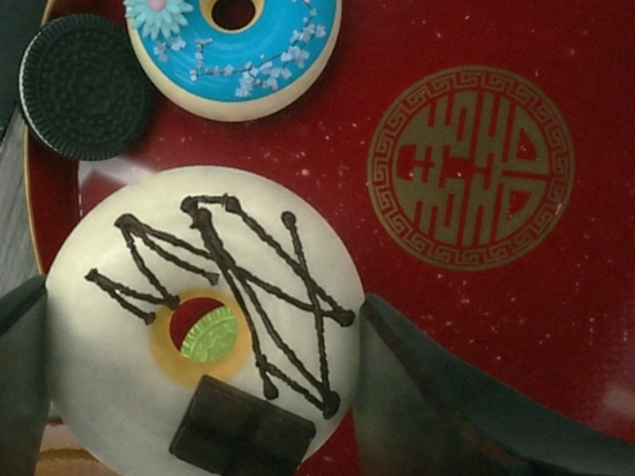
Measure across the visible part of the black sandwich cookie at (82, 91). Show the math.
Real size ≈ 4.6 cm
Edge pixels: (48, 22), (115, 157)
Size in the image = √((115 − 48)² + (157 − 22)²) = 151 px
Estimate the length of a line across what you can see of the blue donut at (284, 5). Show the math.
Real size ≈ 6.4 cm
Edge pixels: (131, 38), (336, 38)
Size in the image = 336 − 131 = 205 px
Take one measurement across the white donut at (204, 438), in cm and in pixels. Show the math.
Real size ≈ 6.1 cm
Edge pixels: (46, 317), (359, 344)
Size in the image = √((359 − 46)² + (344 − 317)²) = 314 px
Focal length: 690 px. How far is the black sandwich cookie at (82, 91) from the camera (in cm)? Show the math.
Depth = focal length × real size / size in the image = 690 × 4.6 / 151 = 21.0 cm
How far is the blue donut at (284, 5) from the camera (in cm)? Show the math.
Depth = focal length × real size / size in the image = 690 × 6.4 / 205 = 21.5 cm
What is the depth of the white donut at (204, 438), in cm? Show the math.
Depth = focal length × real size / size in the image = 690 × 6.1 / 314 = 13.4 cm
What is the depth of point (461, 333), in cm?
24.5
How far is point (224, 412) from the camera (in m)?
0.13
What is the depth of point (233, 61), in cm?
21.0
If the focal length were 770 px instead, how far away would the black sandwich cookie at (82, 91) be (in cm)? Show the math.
Depth = focal length × real size / size in the image = 770 × 4.6 / 151 = 23.5 cm
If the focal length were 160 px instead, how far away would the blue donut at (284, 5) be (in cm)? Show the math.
Depth = focal length × real size / size in the image = 160 × 6.4 / 205 = 5.0 cm
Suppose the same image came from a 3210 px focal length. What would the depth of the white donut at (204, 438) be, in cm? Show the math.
Depth = focal length × real size / size in the image = 3210 × 6.1 / 314 = 62.4 cm
